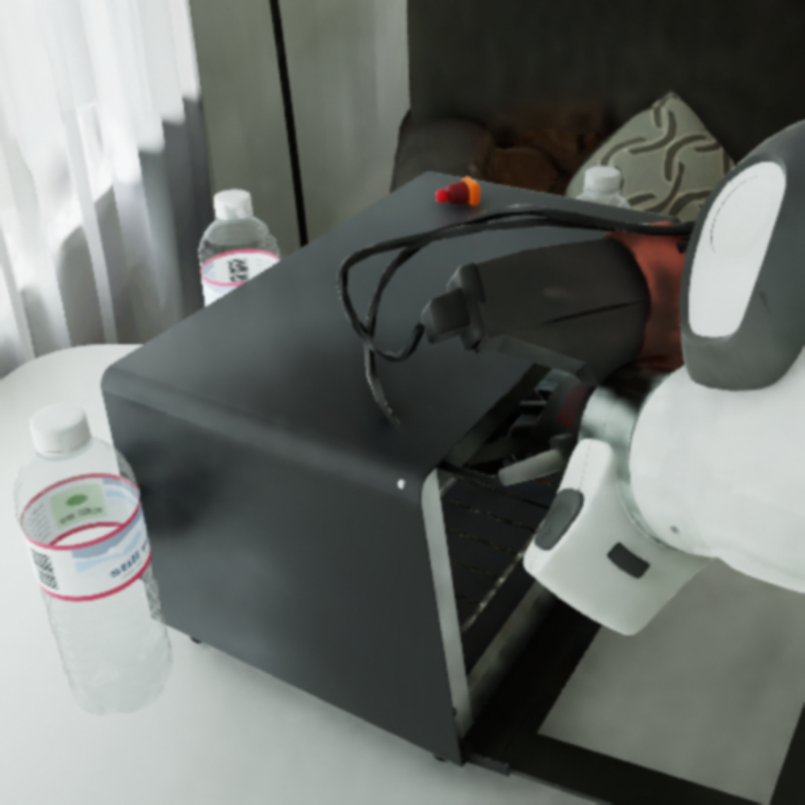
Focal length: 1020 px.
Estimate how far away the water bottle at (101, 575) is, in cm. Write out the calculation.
Physical span ≈ 6.0 cm
Edges: (40, 591), (152, 563)
Apparent span = √((152 − 40)² + (591 − 563)²) = 115 px
Distance from the camera = focal length × physical span / apparent span = 1020 × 6.0 / 115 = 53.2 cm
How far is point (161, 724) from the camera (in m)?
0.60
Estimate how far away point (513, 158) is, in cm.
181.9
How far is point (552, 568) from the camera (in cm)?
45.1
